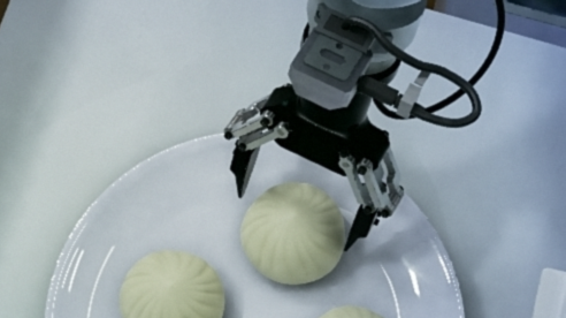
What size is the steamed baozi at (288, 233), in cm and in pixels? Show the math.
Real size ≈ 7.8 cm
Edges: (240, 233), (344, 233)
Apparent size = 344 - 240 = 104 px
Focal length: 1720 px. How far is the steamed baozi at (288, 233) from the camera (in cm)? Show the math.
Depth = focal length * real size / apparent size = 1720 * 7.8 / 104 = 129.0 cm
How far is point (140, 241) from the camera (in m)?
1.324
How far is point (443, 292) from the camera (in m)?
1.292
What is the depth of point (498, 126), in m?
1.358
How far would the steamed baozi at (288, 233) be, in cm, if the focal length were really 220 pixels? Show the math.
Depth = focal length * real size / apparent size = 220 * 7.8 / 104 = 16.5 cm
